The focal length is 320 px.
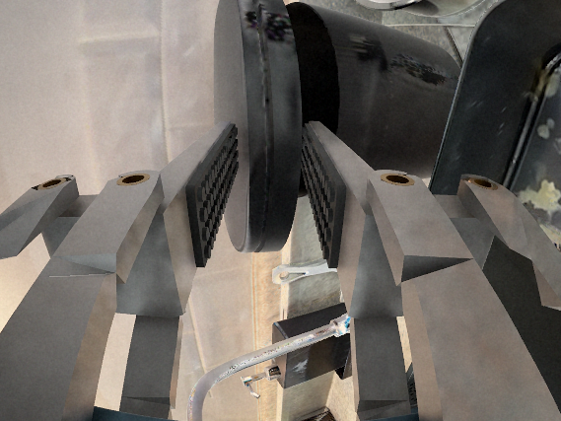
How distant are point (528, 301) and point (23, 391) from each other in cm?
27.8

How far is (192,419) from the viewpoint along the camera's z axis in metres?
0.250

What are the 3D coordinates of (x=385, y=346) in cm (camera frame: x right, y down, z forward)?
(1.9, 2.4, 5.2)

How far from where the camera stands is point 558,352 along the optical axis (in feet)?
0.476

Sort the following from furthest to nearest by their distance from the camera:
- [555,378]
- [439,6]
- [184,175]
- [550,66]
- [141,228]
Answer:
[439,6], [550,66], [555,378], [184,175], [141,228]

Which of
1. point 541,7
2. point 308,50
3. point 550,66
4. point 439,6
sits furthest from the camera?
point 308,50

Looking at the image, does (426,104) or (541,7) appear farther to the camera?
(426,104)

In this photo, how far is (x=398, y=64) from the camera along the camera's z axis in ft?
0.656

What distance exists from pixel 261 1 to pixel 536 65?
0.211 m

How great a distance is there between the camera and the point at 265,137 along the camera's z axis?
0.124 m

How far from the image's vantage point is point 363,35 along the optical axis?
19.0cm

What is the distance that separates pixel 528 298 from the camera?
190 millimetres

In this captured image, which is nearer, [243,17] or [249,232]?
[243,17]

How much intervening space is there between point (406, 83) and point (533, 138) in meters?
0.120

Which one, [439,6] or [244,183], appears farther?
[439,6]

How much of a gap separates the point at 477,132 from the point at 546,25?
92mm

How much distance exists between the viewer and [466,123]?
0.173m

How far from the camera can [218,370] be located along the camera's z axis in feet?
1.028

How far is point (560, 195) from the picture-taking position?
18.3cm

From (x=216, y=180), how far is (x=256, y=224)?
6.7 centimetres

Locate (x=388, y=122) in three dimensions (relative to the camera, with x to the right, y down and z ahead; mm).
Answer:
(75, -61, 207)

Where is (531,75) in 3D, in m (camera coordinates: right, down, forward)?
(0.192, -0.105, 0.175)

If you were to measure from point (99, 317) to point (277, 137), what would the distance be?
0.109 m
